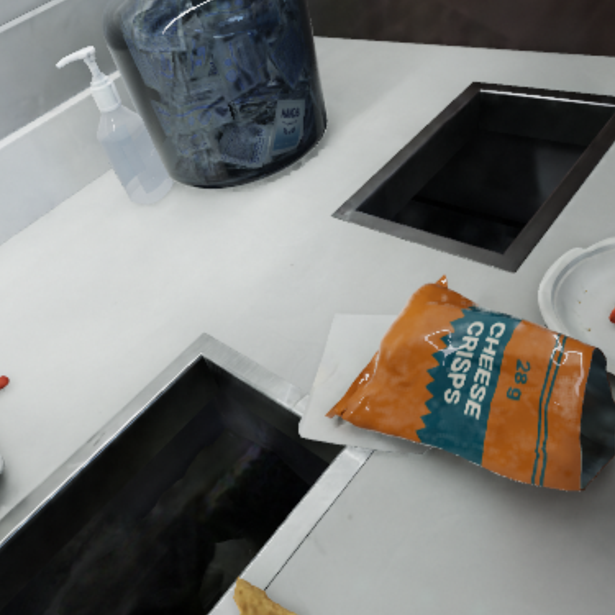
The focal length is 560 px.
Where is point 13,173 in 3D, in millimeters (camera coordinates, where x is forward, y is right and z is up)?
(643, -352, 161)

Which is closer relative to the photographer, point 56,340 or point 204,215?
point 56,340

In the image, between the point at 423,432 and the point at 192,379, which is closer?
the point at 423,432

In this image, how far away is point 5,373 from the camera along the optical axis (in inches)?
19.62

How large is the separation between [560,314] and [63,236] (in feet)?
1.746

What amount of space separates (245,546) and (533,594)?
16.08 inches

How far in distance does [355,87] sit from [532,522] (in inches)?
23.72

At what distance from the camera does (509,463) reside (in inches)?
12.16

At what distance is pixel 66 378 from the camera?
0.478m

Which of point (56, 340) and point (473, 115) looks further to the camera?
point (473, 115)

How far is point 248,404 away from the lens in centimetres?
47.0

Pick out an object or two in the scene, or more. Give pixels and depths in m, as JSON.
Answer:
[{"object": "orange chips bag", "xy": [510, 391], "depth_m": 0.305}, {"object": "clear pump bottle", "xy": [150, 186], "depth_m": 0.638}]

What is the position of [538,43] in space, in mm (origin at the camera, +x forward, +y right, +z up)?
(710, 285, 328)

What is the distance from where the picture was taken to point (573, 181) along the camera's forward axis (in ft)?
1.724

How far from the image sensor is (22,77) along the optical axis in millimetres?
630

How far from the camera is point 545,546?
31.6cm

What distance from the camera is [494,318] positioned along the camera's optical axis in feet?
1.036

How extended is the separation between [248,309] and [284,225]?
118mm
